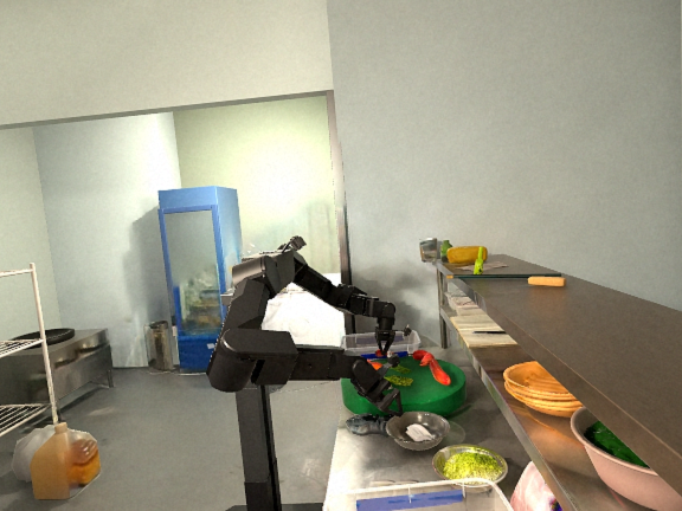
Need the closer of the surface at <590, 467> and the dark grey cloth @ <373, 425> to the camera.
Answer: The surface at <590, 467>.
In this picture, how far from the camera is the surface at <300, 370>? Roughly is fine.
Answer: 1.0 meters.
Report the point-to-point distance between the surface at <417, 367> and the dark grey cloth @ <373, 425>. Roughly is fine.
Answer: 0.4 meters.
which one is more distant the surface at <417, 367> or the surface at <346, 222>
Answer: The surface at <346, 222>.
